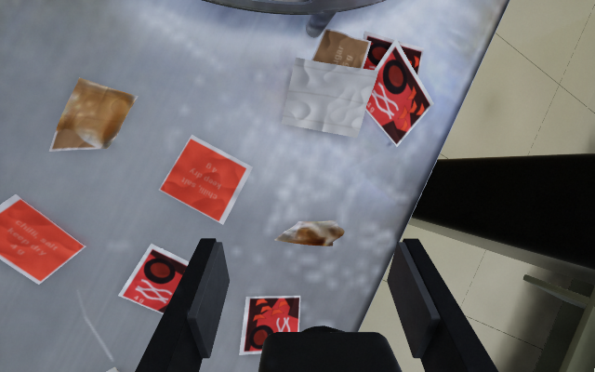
Prompt: Can you tell if the red packet @ <30, 229> is more than 38 cm away from the camera?
Response: nope

Prompt: What is the true 3D distance from the red packet @ <30, 229> to pixel <573, 225> (cm)? Round it.
Response: ~58 cm

Prompt: What's the camera's distance to the brown packet @ <85, 129> (cm)? Round it.
Response: ~19 cm

Prompt: depth check: pixel <402, 59> beyond pixel <23, 270>?
Response: yep

Prompt: Pixel <327, 99> and pixel <573, 225>: how much farther off is the second one (cm)? Round it.
Response: ~15 cm

Prompt: Compute the norm of the vector from the brown packet @ <85, 129> to pixel <23, 270>. Use cm. Round it.
Response: ~11 cm

